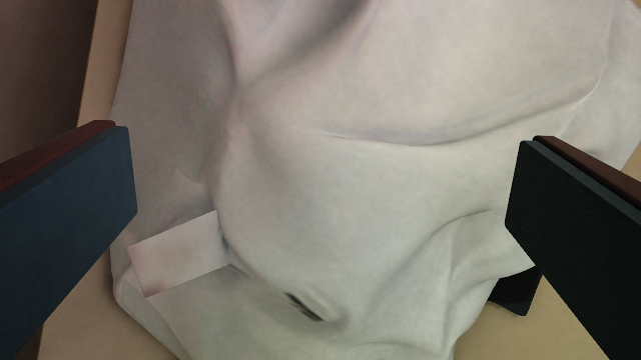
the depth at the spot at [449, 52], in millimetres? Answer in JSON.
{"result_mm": 200}
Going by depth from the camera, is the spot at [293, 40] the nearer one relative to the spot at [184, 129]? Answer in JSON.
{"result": true}
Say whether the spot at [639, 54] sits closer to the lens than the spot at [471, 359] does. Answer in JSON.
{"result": true}
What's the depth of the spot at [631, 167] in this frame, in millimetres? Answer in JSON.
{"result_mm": 313}
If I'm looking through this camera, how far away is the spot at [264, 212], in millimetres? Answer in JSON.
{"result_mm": 211}
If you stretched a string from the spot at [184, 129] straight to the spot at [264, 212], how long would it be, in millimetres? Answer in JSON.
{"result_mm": 73}
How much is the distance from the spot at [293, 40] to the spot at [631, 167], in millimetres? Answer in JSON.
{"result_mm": 245}
